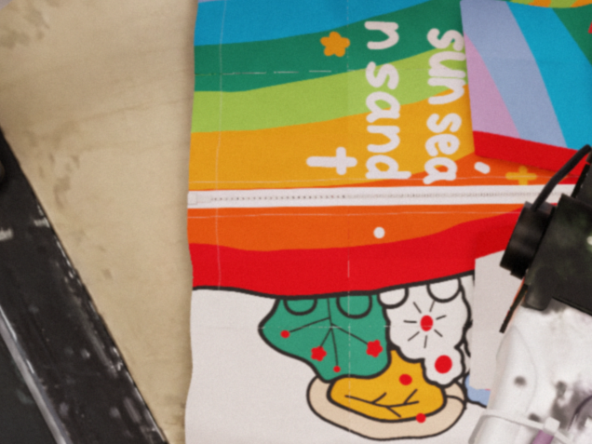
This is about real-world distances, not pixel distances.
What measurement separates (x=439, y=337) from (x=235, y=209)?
0.554ft

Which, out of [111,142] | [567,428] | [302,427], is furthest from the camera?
[111,142]

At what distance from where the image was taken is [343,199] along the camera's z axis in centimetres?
108.6

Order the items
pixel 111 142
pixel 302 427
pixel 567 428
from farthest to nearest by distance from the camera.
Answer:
pixel 111 142
pixel 302 427
pixel 567 428

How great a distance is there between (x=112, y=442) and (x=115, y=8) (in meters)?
0.320

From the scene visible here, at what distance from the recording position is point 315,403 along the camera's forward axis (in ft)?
3.477

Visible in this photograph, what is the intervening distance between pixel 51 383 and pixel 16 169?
0.159 metres

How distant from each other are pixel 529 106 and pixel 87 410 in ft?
1.235

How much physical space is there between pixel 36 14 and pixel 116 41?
2.55 inches

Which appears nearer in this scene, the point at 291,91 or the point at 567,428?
the point at 567,428

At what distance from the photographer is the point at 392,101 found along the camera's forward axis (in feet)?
3.593

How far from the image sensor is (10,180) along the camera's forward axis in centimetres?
112.3

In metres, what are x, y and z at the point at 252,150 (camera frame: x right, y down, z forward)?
(-0.031, -0.051, 1.096)

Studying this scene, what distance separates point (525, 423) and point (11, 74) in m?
0.609

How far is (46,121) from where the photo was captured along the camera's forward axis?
113.5cm

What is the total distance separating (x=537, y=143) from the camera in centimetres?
107.5

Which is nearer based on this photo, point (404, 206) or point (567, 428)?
point (567, 428)

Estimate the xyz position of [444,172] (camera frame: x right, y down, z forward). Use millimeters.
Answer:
(104, -35, 1084)

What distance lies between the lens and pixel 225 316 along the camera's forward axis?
1.077 meters

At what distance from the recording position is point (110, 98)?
1134 mm

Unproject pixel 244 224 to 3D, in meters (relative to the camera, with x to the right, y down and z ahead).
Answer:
(-0.036, 0.002, 1.088)

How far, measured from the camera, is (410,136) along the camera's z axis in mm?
1089
